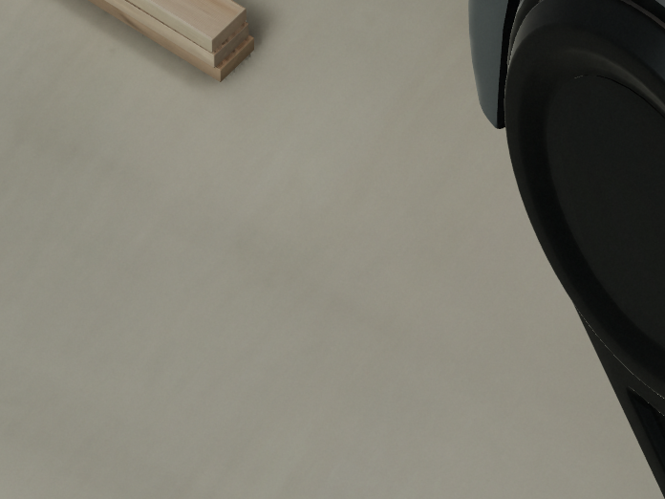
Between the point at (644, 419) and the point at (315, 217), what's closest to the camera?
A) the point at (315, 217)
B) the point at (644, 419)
B

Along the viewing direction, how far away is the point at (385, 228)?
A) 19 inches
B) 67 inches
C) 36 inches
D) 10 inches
C

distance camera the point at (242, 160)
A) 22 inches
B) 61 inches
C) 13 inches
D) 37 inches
D

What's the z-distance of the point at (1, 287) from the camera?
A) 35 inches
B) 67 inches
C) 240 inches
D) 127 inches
A

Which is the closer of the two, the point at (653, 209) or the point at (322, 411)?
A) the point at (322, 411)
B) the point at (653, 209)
B

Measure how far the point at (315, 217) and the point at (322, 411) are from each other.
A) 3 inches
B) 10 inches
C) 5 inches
A

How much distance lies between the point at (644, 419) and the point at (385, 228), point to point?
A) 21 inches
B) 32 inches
A

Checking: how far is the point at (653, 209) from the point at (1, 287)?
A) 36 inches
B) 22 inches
B

